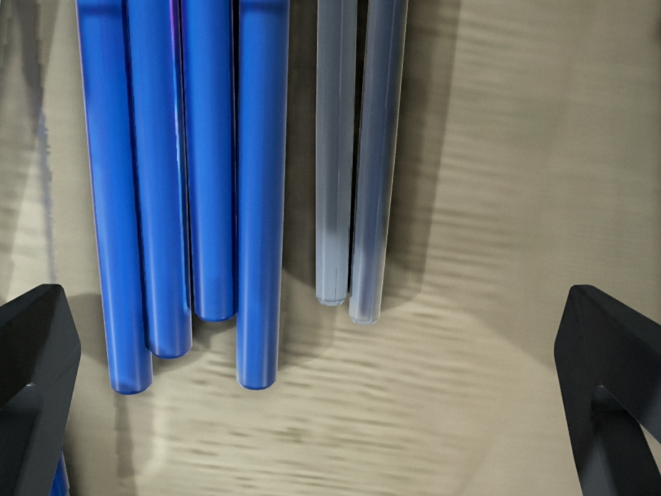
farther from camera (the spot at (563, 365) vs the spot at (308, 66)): the spot at (308, 66)
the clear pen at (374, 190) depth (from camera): 159 mm
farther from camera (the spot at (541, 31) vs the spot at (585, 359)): the spot at (541, 31)
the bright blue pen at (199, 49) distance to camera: 149 mm
